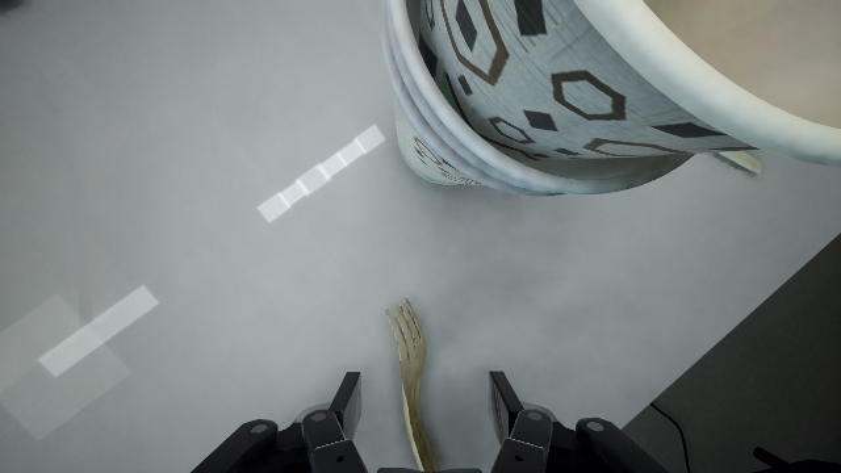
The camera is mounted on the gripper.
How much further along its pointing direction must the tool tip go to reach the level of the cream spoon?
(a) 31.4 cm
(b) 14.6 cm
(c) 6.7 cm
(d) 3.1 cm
c

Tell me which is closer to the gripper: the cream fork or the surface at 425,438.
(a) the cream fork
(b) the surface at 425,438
a

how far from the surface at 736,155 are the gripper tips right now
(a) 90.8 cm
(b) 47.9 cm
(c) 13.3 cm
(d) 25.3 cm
d

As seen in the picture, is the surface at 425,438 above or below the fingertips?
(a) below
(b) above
a

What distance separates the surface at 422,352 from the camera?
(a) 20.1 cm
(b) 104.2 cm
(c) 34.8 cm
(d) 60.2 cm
a

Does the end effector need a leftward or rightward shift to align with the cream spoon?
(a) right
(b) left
a

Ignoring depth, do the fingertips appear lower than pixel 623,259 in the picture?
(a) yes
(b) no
a

